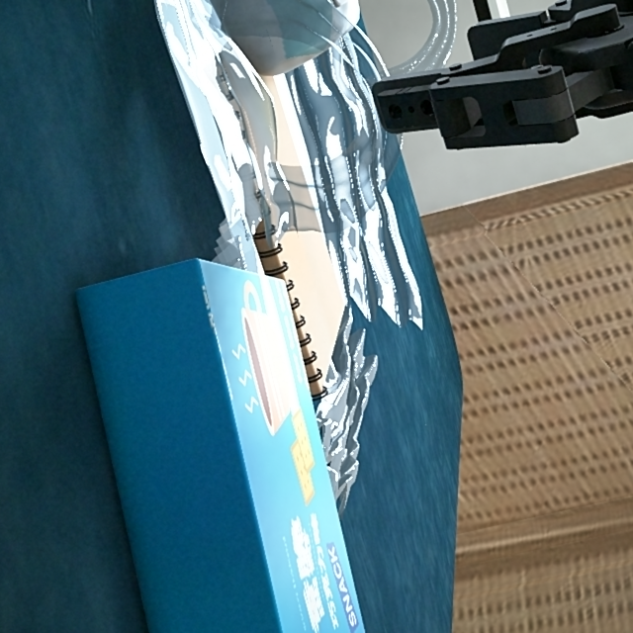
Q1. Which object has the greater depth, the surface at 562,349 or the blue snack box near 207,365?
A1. The surface at 562,349.

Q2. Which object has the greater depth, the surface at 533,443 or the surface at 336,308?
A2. The surface at 533,443.

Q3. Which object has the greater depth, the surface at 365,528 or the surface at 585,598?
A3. The surface at 585,598.

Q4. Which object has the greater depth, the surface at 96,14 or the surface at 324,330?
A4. The surface at 324,330.

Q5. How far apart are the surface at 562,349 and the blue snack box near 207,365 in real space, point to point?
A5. Approx. 1.172 meters.

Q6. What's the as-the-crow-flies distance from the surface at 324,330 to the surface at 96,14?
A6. Approx. 0.303 meters.

